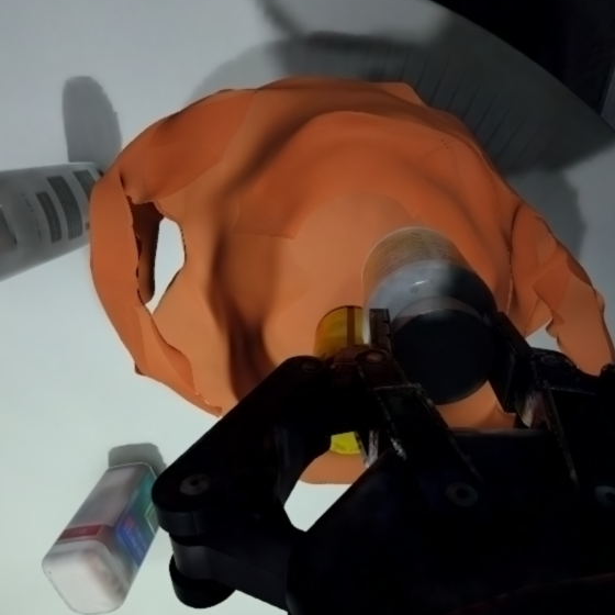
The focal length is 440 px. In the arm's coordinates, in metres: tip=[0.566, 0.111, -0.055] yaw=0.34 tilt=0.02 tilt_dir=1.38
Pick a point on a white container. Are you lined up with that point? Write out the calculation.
White container: pixel (113, 551)
Spot straight below the gripper: (419, 299)
Gap right in the image ≈ -0.195 m
Gap up in the image ≈ -0.198 m
Image right, in the arm's axes = (cos(yaw), sin(yaw)) = (cos(0.34), sin(0.34)) = (0.943, 0.333)
Image up, in the arm's axes = (-sin(yaw), cos(yaw)) = (-0.333, 0.943)
Move = gap right × image right + gap up × image up = -0.195 × (0.943, 0.333) + (-0.198) × (-0.333, 0.943) = (-0.118, -0.252) m
New position = tip + move = (0.566, 0.111) + (-0.118, -0.252) = (0.448, -0.141) m
Distance to move = √((-0.118)² + (-0.252)²) = 0.278 m
Lined up (within 0.02 m)? 0.278 ≥ 0.02, so no
